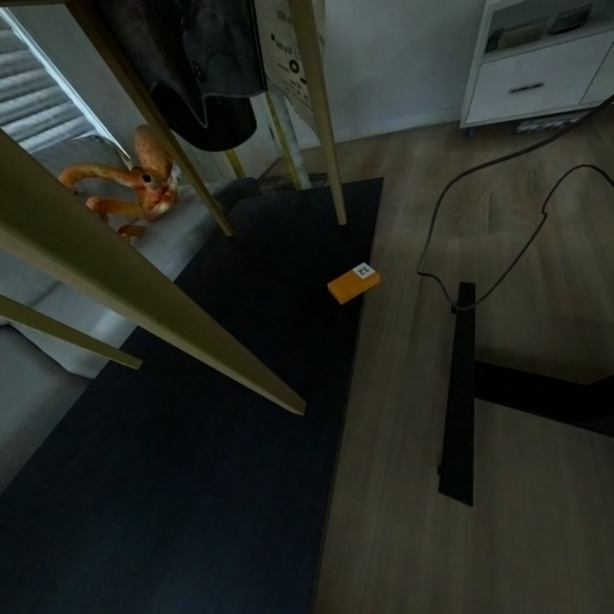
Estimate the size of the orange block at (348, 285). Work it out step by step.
Actual size ≈ 10.0 cm
Edges: (332, 295), (374, 270)
Size in pixels = √((374 − 332)² + (295 − 270)²) = 49 px
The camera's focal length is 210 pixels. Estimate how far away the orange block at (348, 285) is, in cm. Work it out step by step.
Depth = focal length × actual size ÷ size in pixels = 210 × 10.0 ÷ 49 = 42.9 cm
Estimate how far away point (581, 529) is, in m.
0.44
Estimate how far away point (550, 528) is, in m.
0.45
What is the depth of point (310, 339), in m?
0.41
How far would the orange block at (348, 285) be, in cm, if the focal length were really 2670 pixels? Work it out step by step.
Depth = focal length × actual size ÷ size in pixels = 2670 × 10.0 ÷ 49 = 544.9 cm
